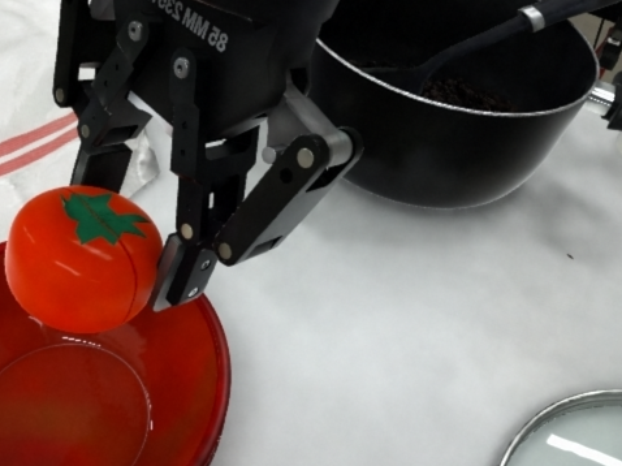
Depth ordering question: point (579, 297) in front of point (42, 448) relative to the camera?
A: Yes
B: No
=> B
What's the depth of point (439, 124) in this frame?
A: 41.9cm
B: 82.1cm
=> A
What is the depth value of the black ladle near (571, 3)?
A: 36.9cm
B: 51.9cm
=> B
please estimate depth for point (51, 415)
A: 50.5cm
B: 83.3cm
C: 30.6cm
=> C
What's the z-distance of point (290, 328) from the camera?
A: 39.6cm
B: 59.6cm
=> A
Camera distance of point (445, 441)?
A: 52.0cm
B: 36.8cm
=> B
